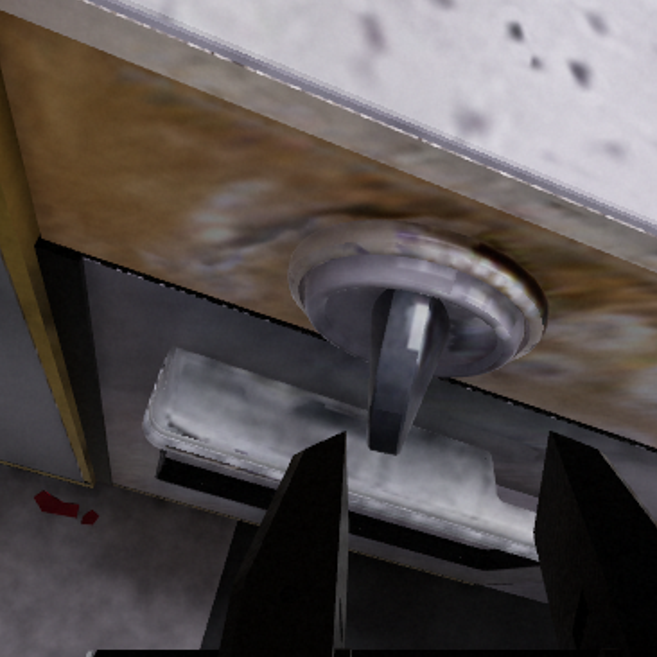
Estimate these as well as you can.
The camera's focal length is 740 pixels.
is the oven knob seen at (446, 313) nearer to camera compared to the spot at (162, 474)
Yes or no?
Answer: yes
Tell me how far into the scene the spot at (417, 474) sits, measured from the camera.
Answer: 0.232 meters
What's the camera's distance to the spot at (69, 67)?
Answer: 0.120 meters
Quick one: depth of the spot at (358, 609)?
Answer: 0.572 meters
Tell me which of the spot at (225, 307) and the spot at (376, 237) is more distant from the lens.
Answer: the spot at (225, 307)
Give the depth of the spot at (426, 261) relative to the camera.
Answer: 0.134 meters
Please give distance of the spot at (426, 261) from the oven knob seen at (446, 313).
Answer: 0.014 meters
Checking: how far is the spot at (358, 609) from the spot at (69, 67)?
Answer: 0.527 meters
